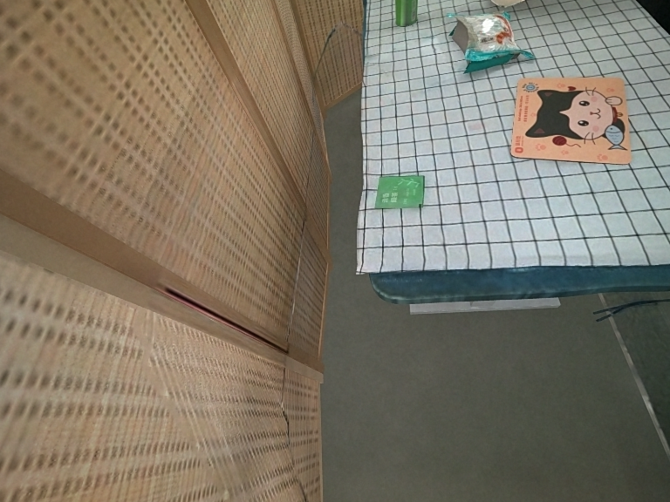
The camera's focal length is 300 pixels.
Query: the green flat packet at pixel column 410, row 193 or the green chips can at pixel column 409, row 17 nearer to camera
Result: The green flat packet
Query: Quick check: how far is the green chips can at pixel column 409, row 17 from the green flat packet at pixel column 410, row 193? Answer in cm.
Result: 67.4 cm
Query: i need the depth for the spot at pixel column 601, row 92
Answer in cm.
Result: 66.5 cm
Query: Assess if the spot at pixel column 557, row 307 is at a larger distance from the camera than the spot at pixel column 566, row 98.
Result: Yes
Query: Depth of the spot at pixel column 422, row 193 from the viewer? Answer in cm.
Result: 63.8 cm
Query: Next, the distance between the spot at pixel column 557, row 307 and the spot at pixel column 566, row 98. Answer in cm.
Result: 77.8 cm
Query: Tell me the distance from the viewpoint to the spot at pixel column 570, row 80. Answer in cm.
Result: 70.0 cm
Query: Which lies at a shorter distance from the camera: the spot at pixel column 654, row 3 or the spot at pixel column 381, row 191?
Result: The spot at pixel column 381, row 191
